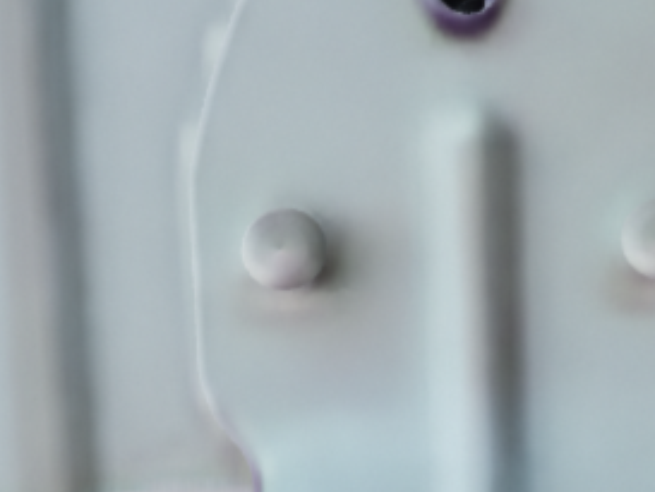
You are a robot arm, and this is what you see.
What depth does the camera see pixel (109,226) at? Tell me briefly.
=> Measured from the camera, pixel (109,226) is 10.1 centimeters away.
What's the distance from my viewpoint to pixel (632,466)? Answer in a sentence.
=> As far as I can tell, pixel (632,466) is 9.3 centimeters from the camera.
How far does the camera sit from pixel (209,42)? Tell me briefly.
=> From the lens, pixel (209,42) is about 9.9 centimeters away.
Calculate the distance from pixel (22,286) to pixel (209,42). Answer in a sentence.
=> Measured point to point, pixel (22,286) and pixel (209,42) are 2.8 centimeters apart.
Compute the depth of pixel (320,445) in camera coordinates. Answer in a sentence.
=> Relative to the camera, pixel (320,445) sits at a depth of 9.7 centimeters.
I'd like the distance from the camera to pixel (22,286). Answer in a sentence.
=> As far as I can tell, pixel (22,286) is 10.0 centimeters from the camera.
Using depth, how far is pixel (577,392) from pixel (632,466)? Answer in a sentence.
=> Pixel (632,466) lies at a distance from pixel (577,392) of about 0.9 centimeters.
